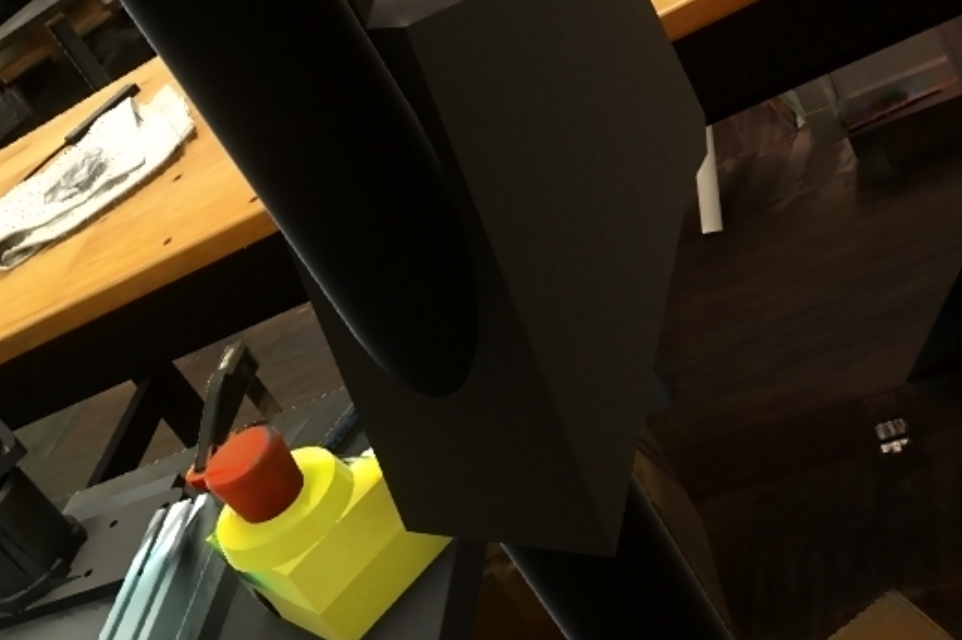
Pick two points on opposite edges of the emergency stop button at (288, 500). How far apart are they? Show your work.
Actual size ≈ 10.7 cm
Edges: (228, 440), (391, 604)
Apparent size = √((391 - 228)² + (604 - 440)²) = 231 px
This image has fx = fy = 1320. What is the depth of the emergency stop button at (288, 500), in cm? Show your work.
Depth = focal length × actual size / apparent size = 1320 × 10.7 / 231 = 61.1 cm
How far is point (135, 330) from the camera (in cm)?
105.3
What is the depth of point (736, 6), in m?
0.729
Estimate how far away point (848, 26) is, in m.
0.776
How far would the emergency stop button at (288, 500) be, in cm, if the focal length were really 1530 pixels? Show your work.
Depth = focal length × actual size / apparent size = 1530 × 10.7 / 231 = 70.9 cm
